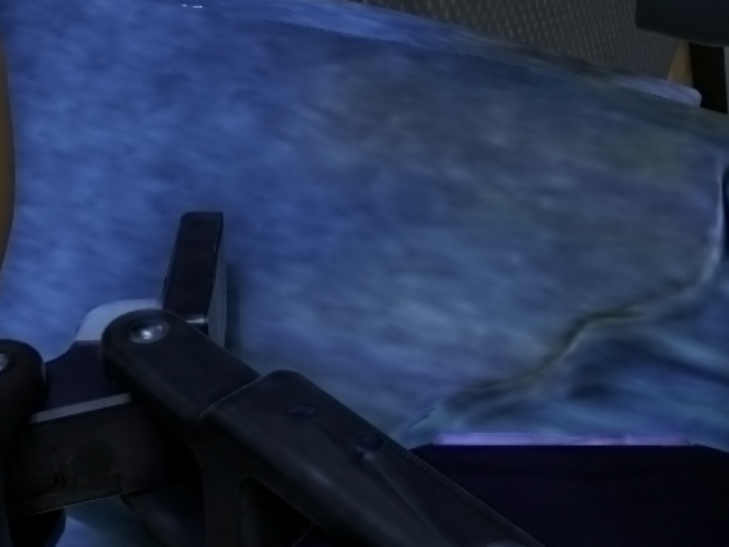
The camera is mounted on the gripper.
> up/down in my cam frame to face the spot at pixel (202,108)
up
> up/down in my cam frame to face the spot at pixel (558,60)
up
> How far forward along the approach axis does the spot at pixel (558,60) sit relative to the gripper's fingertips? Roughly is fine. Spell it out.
two inches
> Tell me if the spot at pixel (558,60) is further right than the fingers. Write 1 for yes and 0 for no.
1
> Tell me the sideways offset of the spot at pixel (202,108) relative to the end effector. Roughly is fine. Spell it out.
left two inches
